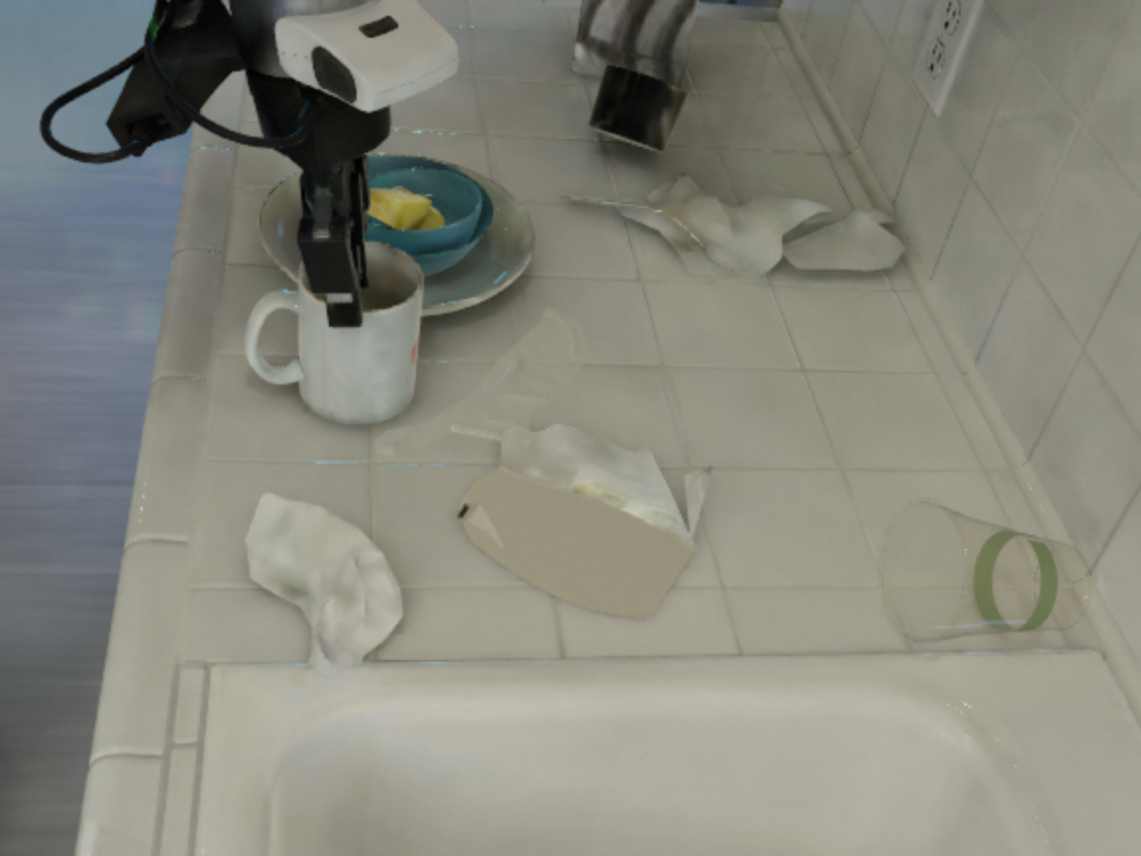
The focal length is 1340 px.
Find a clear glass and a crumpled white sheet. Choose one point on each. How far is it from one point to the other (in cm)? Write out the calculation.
Clear glass: at (937, 559), depth ≈ 88.1 cm
Crumpled white sheet: at (878, 246), depth ≈ 117.1 cm
Difference across the image ≈ 24.6 cm
Depth difference = 117.1 - 88.1 = 29.0 cm
Distance = √(difference across the image² + depth difference²) = √(24.6² + 29.0²) = 38.0 cm
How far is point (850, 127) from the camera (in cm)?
133.4
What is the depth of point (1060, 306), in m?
0.948
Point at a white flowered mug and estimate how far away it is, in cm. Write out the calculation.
Pixel: (385, 347)
Edge pixels: (247, 321), (417, 337)
Span in pixels = √((417 - 247)² + (337 - 321)²) = 171 px
Real span ≈ 11.3 cm
Distance = focal length · real span / span in pixels = 1340 · 11.3 / 171 = 88.5 cm
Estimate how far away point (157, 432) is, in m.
0.902
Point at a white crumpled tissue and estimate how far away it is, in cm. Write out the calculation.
Pixel: (302, 549)
Edge pixels: (268, 493), (373, 647)
Span in pixels = √((373 - 268)² + (647 - 493)²) = 186 px
Real span ≈ 11.3 cm
Distance = focal length · real span / span in pixels = 1340 · 11.3 / 186 = 81.4 cm
